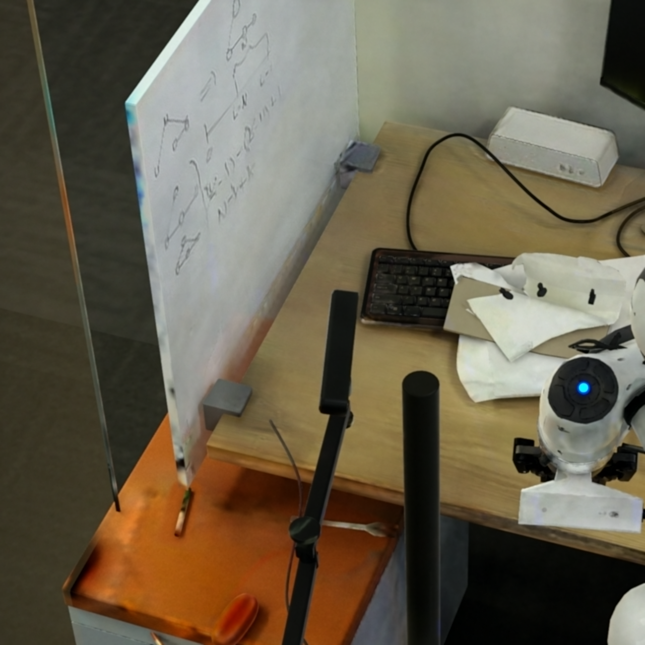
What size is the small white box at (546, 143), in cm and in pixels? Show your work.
Physical size ≈ 19.1 cm
Edge pixels: (492, 130), (616, 161)
Apparent size = √((616 − 492)² + (161 − 130)²) = 128 px
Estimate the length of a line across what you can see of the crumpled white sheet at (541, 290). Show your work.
Physical size ≈ 19.7 cm
Edge pixels: (476, 315), (608, 266)
Apparent size = √((608 − 476)² + (315 − 266)²) = 141 px
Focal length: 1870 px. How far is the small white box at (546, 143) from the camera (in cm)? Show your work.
Depth = focal length × physical size / apparent size = 1870 × 19.1 / 128 = 279.0 cm
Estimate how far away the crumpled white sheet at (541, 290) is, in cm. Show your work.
Depth = focal length × physical size / apparent size = 1870 × 19.7 / 141 = 261.3 cm
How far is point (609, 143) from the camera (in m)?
2.787
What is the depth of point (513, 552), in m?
3.206
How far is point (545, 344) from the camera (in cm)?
250.1
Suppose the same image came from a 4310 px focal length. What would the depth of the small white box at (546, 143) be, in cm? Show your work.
Depth = focal length × physical size / apparent size = 4310 × 19.1 / 128 = 643.1 cm
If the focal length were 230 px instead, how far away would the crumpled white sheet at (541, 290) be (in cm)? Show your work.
Depth = focal length × physical size / apparent size = 230 × 19.7 / 141 = 32.1 cm
